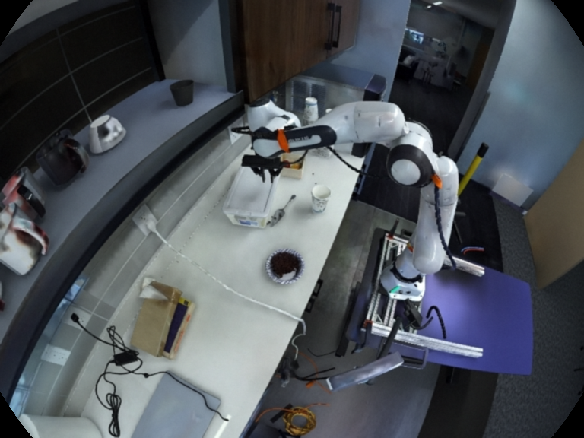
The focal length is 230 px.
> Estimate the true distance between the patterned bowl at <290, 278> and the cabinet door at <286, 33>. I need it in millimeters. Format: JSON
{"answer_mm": 846}
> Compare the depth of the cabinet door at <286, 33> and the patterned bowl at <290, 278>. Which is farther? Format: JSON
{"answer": "patterned bowl"}
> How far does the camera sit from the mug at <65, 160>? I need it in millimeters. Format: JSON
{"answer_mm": 249}
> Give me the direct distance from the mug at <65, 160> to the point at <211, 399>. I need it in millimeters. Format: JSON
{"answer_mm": 795}
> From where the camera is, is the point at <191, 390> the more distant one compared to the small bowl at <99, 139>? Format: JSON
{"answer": true}
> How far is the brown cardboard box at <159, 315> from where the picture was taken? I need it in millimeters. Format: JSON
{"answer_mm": 694}
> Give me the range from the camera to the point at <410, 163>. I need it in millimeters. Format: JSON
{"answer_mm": 448}
